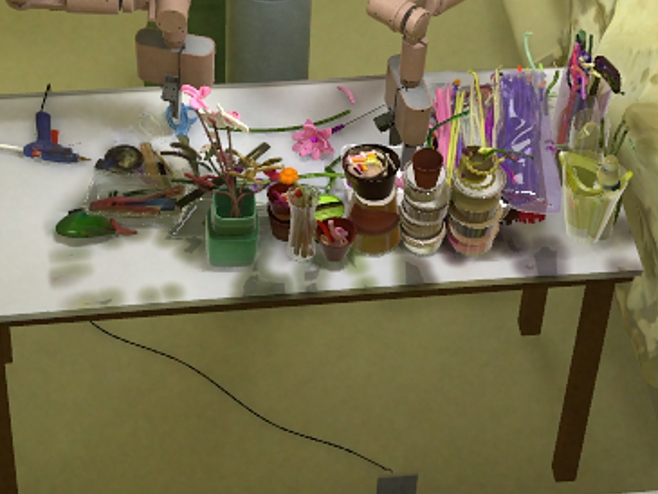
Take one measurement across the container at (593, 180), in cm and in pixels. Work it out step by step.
Actual span ≈ 12.4 cm
Edge pixels: (562, 183), (628, 178)
Span in pixels = √((628 - 562)² + (183 - 178)²) = 66 px
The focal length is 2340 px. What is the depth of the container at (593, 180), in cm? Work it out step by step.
Distance from the camera = focal length · actual span / span in pixels = 2340 · 12.4 / 66 = 439.6 cm
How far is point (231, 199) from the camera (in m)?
4.297
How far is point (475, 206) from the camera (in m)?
4.290
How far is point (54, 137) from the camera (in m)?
4.559
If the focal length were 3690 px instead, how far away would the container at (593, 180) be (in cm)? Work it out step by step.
Distance from the camera = focal length · actual span / span in pixels = 3690 · 12.4 / 66 = 693.3 cm
